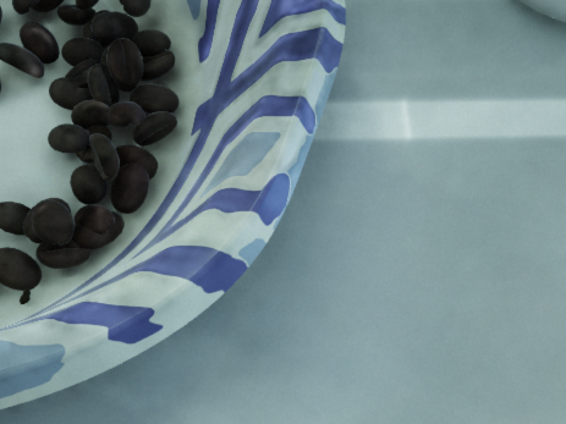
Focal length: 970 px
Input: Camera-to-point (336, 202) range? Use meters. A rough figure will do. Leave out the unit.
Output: 0.19
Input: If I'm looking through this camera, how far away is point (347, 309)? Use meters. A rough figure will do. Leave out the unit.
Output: 0.18
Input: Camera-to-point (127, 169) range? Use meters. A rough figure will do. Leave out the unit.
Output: 0.18
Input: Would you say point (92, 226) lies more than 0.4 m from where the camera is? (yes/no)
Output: no
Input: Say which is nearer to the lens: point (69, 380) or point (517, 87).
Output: point (69, 380)
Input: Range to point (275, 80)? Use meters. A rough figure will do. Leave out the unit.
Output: 0.16
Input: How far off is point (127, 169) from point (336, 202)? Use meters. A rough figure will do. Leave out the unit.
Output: 0.04
